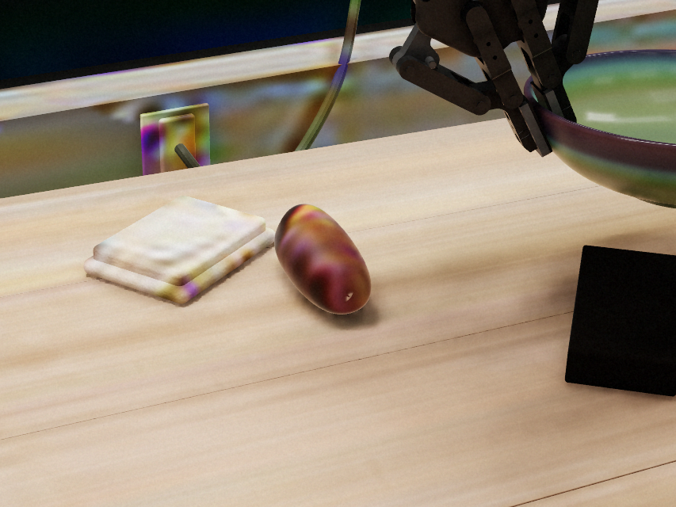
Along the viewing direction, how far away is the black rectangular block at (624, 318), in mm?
809 millimetres
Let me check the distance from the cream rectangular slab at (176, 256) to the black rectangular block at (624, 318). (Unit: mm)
277 millimetres
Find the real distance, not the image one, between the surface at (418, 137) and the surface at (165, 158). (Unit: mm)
268 millimetres
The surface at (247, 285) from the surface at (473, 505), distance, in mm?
255 millimetres
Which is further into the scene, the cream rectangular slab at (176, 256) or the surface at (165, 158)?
the surface at (165, 158)
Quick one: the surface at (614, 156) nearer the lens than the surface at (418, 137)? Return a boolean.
true
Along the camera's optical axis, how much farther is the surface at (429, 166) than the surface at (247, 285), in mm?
175 millimetres
